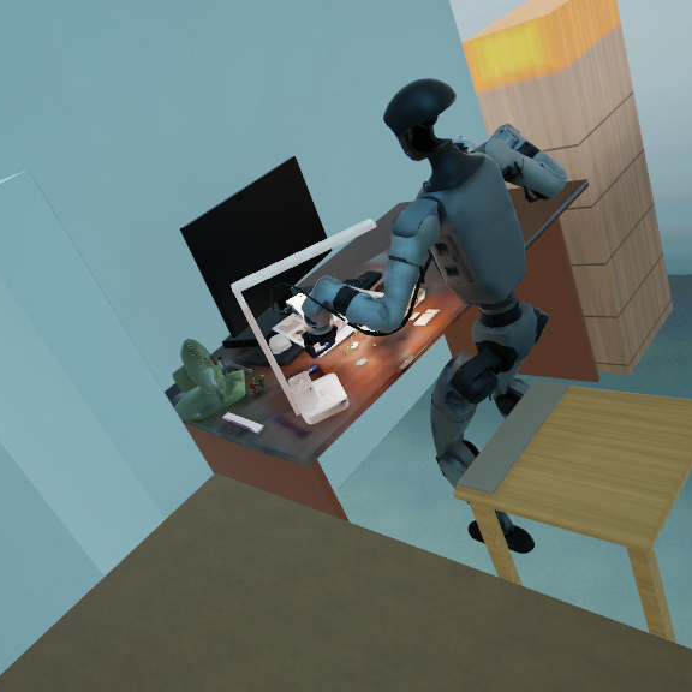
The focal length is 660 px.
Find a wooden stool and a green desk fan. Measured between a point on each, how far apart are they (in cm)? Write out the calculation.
Wooden stool: at (598, 477), depth ≈ 135.9 cm
Green desk fan: at (198, 397), depth ≈ 171.2 cm
Offset across the image ≈ 90.1 cm
Depth offset = 171.2 - 135.9 = 35.3 cm
Total distance = √(offset across the image² + depth offset²) = √(90.1² + 35.3²) = 96.8 cm
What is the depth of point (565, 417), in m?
1.554
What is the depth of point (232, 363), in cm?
180.8
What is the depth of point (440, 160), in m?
1.306
